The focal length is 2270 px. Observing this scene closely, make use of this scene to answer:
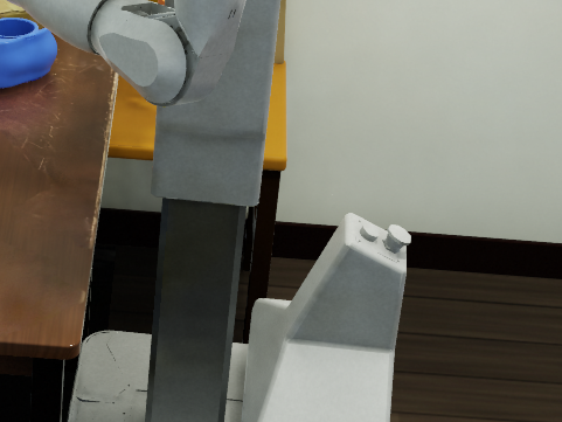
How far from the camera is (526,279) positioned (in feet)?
14.68

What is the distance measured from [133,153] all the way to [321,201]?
0.61 metres

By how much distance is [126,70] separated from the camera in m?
2.88

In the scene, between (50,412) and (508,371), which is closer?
(50,412)

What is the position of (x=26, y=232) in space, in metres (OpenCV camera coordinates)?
(-0.347, 0.029, 3.098)

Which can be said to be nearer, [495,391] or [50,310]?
[50,310]

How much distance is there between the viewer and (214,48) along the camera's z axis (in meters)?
2.84

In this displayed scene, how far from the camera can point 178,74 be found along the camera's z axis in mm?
2843

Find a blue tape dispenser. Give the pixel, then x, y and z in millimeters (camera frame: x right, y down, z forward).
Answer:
(6, 62), at (-409, -221, 3380)

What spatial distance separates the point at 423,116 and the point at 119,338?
2.750ft

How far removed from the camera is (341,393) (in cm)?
340.5

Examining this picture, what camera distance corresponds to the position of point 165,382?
3.47 metres

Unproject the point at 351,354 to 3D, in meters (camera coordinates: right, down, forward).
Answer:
(0.106, 0.217, 3.430)

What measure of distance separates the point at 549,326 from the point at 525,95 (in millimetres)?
449

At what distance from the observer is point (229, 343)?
342.7 cm

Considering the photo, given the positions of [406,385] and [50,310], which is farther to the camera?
[406,385]

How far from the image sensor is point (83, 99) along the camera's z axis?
3.41 meters

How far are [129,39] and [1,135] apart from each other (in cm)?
49.7
